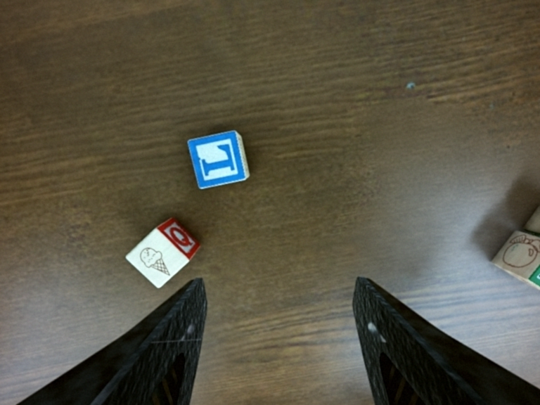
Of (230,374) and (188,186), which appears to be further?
(230,374)

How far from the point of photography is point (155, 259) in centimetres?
16.9

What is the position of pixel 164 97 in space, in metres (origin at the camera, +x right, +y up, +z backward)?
(-0.073, 0.073, -0.181)

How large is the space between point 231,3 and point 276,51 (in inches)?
1.62

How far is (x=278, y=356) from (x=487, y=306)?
0.174 m

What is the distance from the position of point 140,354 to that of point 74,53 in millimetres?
207

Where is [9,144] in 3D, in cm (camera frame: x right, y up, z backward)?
(-18.5, 4.1, -18.5)

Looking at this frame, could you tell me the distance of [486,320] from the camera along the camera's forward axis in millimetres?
213

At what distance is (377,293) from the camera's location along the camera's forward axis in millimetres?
79

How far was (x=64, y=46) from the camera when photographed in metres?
0.174

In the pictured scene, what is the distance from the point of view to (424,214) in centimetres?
19.7

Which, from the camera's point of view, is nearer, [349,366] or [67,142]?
[67,142]

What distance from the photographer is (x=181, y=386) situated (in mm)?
75

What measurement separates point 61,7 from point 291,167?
18.4 cm

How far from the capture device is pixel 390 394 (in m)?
0.072

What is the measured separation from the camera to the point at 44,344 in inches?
8.37

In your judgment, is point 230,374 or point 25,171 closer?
point 25,171
